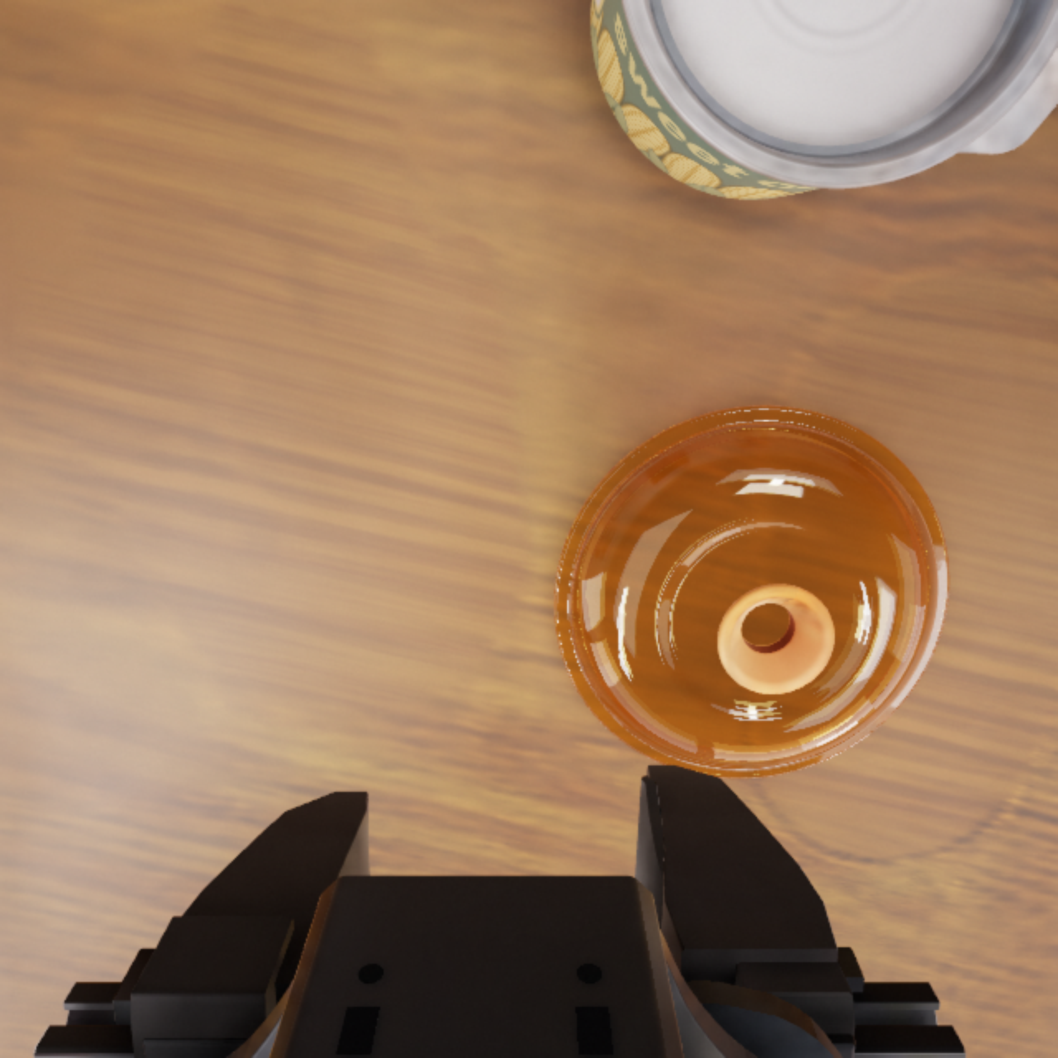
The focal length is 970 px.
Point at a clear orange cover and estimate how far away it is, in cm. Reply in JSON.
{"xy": [705, 587], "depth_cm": 20.2}
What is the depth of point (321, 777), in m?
0.231
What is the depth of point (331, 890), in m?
0.081
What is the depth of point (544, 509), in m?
0.214
